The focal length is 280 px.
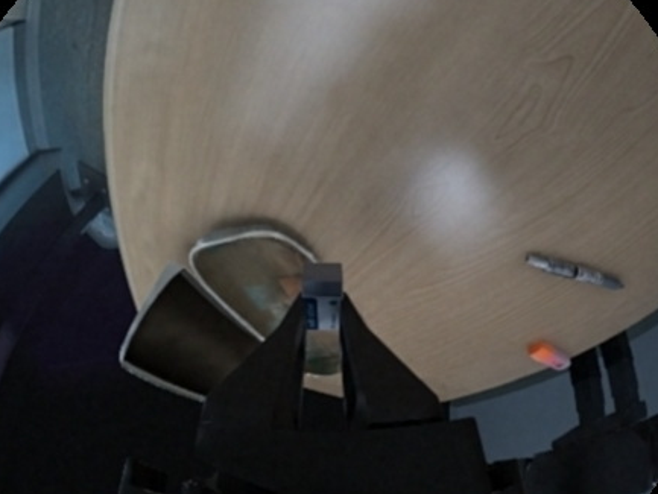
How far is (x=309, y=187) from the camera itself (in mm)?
159

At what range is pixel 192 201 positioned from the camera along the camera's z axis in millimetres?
180

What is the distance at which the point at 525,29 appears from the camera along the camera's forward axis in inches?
2.84

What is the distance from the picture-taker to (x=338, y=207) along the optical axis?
166 mm

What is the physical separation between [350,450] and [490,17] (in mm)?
157

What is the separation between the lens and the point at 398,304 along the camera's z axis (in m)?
0.233

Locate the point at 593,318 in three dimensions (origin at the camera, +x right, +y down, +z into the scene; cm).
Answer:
(30.3, 7.6, 20.6)

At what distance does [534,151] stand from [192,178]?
20.5 centimetres

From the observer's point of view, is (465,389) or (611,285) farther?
(465,389)

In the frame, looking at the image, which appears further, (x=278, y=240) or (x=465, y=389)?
(x=465, y=389)

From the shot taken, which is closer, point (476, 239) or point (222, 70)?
point (222, 70)

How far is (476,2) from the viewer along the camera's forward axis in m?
0.071

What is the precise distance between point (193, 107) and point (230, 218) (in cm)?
8.3

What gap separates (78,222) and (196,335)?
1.231m

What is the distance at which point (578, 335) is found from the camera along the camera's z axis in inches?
9.22

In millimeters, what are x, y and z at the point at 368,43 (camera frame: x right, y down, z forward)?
(17, -88, 96)

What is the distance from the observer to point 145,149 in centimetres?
15.0
